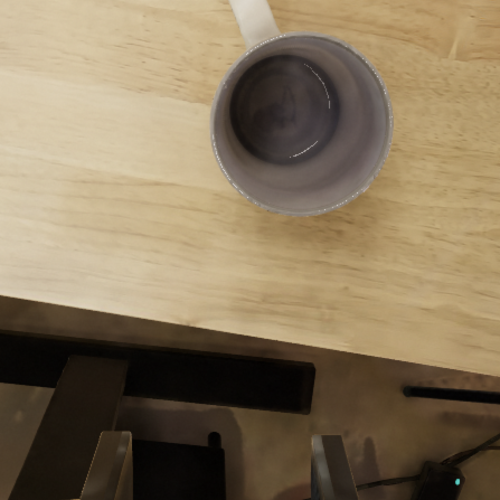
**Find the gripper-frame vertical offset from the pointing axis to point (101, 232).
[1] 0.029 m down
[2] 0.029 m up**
[1] 0.029 m down

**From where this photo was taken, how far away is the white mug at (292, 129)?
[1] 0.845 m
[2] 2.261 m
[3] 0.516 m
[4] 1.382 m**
[3] 0.516 m

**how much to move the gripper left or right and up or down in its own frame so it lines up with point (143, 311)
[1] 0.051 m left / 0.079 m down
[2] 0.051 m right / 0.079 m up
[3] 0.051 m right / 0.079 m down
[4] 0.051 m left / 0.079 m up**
[1] 0.051 m left / 0.079 m down

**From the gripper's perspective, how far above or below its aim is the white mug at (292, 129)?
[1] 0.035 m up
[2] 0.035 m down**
[1] 0.035 m up

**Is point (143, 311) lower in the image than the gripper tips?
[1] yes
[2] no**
[2] no

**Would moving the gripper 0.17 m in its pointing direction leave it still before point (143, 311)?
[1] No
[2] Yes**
[2] Yes

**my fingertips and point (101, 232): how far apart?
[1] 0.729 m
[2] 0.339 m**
[2] 0.339 m

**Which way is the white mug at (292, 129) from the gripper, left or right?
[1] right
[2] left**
[1] right

